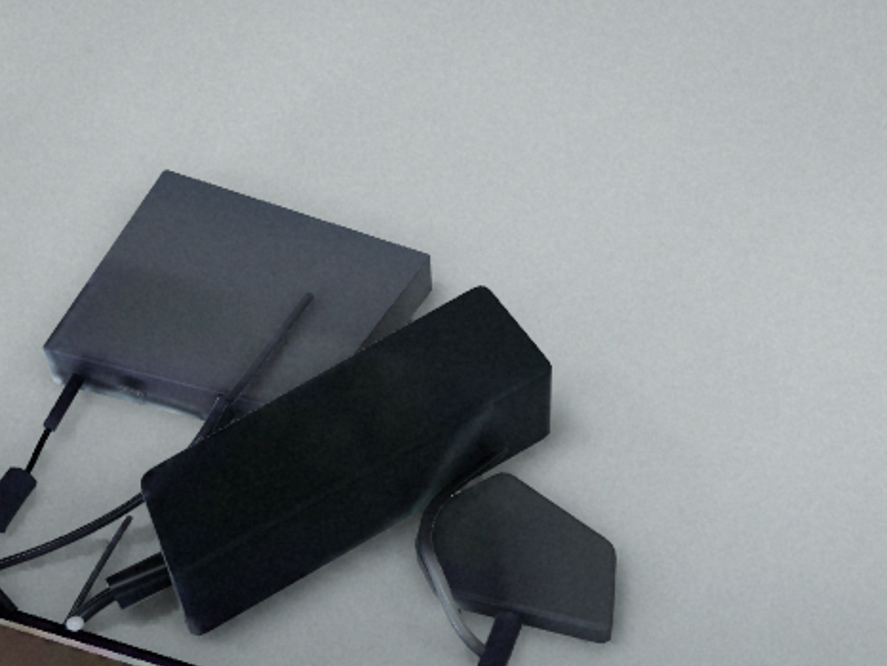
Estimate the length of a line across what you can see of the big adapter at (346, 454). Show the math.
Physical span ≈ 20.7 cm
Edges: (163, 559), (536, 346)
Span in pixels = sqrt((536 - 163)^2 + (559 - 346)^2) = 430 px
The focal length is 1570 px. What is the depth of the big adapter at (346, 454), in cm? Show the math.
Depth = focal length * physical span / span in pixels = 1570 * 20.7 / 430 = 75.6 cm
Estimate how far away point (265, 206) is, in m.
0.887
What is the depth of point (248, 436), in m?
0.746
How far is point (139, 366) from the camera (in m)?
0.804
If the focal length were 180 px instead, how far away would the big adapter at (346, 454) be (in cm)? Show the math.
Depth = focal length * physical span / span in pixels = 180 * 20.7 / 430 = 8.7 cm
